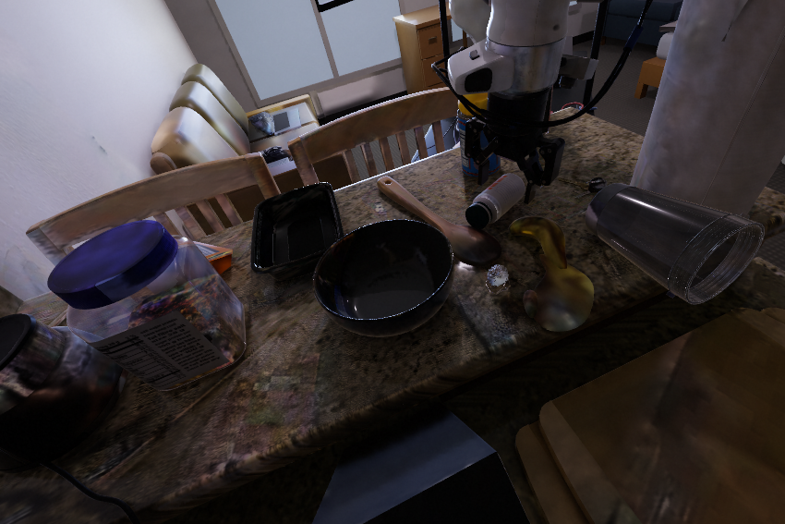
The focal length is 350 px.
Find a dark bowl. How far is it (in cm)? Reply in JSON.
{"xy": [416, 264], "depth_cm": 50.8}
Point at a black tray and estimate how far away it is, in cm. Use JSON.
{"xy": [278, 236], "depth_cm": 64.0}
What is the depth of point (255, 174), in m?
0.756
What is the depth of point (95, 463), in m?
0.390
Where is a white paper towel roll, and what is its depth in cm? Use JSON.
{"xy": [731, 136], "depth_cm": 38.1}
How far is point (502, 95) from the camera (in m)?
0.418
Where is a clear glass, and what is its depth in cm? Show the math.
Position in the image: (693, 234)
Opposite edges: (660, 284), (680, 199)
Size in the image = √((680 - 660)² + (284 - 199)²) = 87 px
True size ≈ 9.7 cm
Distance = focal length · true size / size in the image = 350 · 9.7 / 87 = 39.0 cm
